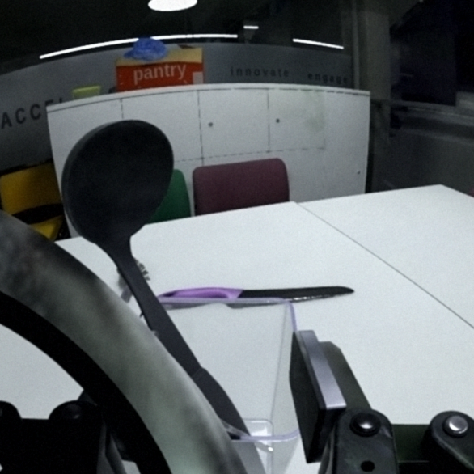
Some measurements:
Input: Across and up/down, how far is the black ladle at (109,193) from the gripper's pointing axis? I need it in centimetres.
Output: In the end effector's frame, pointing the fingers straight at the black ladle at (109,193) calls for a shift of 9.7 centimetres to the left and 4.6 centimetres up.
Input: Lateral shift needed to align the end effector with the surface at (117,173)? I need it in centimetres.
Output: Roughly 9.1 centimetres to the left for the surface at (117,173).
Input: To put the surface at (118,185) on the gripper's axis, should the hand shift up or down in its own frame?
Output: In the end effector's frame, pointing straight at the surface at (118,185) requires the gripper to move up.
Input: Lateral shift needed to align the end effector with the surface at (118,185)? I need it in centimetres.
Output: Roughly 9.1 centimetres to the left for the surface at (118,185).
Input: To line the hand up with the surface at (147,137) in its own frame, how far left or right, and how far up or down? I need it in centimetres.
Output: Aligning the claw with the surface at (147,137) in the end effector's frame takes 6.3 centimetres to the left and 8.7 centimetres up.
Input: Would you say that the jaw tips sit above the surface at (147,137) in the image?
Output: No.
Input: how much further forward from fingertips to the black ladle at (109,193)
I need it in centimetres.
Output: About 13.3 centimetres.
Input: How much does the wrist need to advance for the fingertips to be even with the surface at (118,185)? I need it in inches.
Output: 5.4 inches along the approach axis.
